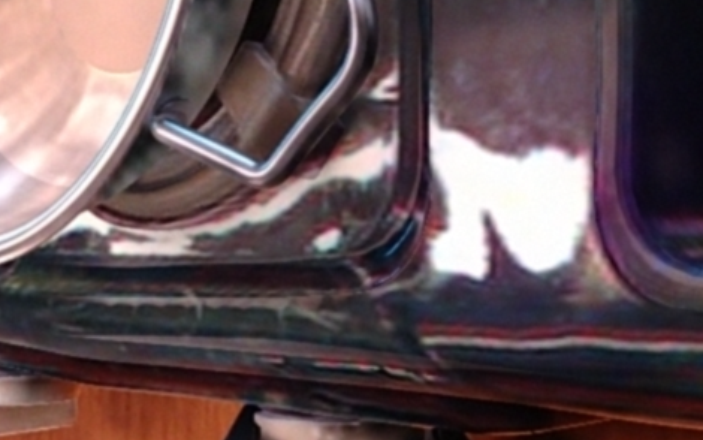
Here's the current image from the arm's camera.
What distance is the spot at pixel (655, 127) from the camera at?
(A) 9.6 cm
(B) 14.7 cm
(B)
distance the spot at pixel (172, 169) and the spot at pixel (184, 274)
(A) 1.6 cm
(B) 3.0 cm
(A)
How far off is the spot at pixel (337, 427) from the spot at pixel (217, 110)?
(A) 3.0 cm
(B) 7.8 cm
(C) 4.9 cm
(C)
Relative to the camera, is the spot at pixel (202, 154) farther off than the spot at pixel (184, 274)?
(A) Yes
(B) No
(B)
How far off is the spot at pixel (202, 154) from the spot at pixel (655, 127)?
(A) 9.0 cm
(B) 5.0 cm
(B)
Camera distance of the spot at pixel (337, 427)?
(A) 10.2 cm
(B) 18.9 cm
(B)
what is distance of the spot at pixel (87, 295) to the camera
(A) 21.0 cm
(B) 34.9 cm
(A)
